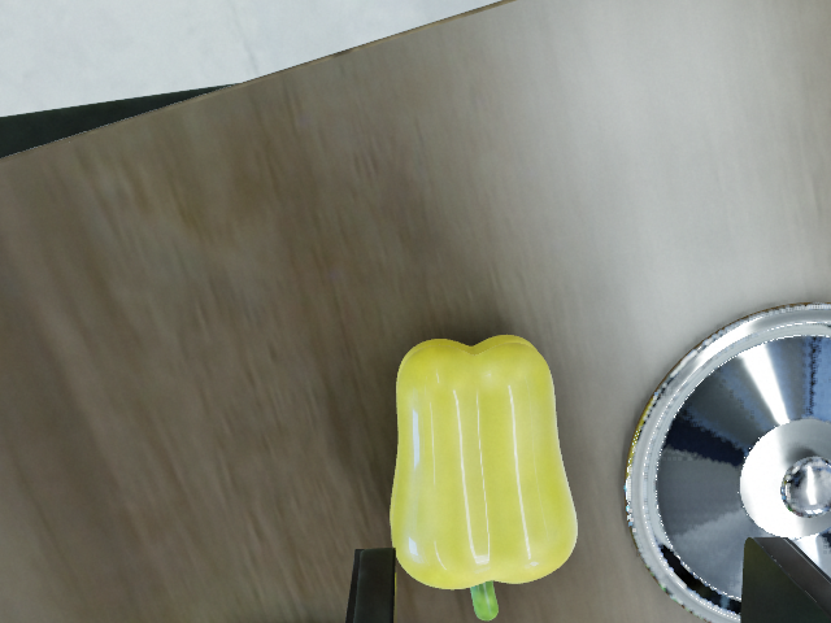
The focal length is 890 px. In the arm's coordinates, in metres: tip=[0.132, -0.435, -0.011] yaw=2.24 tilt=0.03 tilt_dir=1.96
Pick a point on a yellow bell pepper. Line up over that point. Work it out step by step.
Yellow bell pepper: at (475, 448)
Spot straight below the gripper: (534, 508)
Offset right in the picture ≈ -0.013 m
Offset up in the picture ≈ 0.013 m
Picture right, in the arm's axes = (cos(yaw), sin(yaw)) = (cos(2.24), sin(2.24)) = (-0.620, 0.784)
Picture up, in the arm's axes = (-sin(yaw), cos(yaw)) = (-0.784, -0.620)
Move = offset right × picture right + offset up × picture up = -0.013 × (-0.620, 0.784) + 0.013 × (-0.784, -0.620) = (-0.002, -0.018) m
Target = tip + move = (0.132, -0.435) + (-0.002, -0.018) = (0.130, -0.453) m
Length of the move = √((-0.002)² + (-0.018)²) = 0.018 m
Lined up to begin with (within 0.02 m)? 0.018 < 0.02, so yes
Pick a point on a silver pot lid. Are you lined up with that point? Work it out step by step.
Silver pot lid: at (778, 399)
Spot straight below the gripper: (534, 508)
Offset right in the picture ≈ 0.074 m
Offset up in the picture ≈ 0.011 m
Picture right, in the arm's axes = (cos(yaw), sin(yaw)) = (cos(2.24), sin(2.24)) = (-0.620, 0.784)
Picture up, in the arm's axes = (-sin(yaw), cos(yaw)) = (-0.784, -0.620)
Move = offset right × picture right + offset up × picture up = 0.074 × (-0.620, 0.784) + 0.011 × (-0.784, -0.620) = (-0.055, 0.051) m
Target = tip + move = (0.132, -0.435) + (-0.055, 0.051) = (0.077, -0.384) m
Length of the move = √((-0.055)² + 0.051²) = 0.075 m
Lined up (within 0.02 m)? 0.075 ≥ 0.02, so no
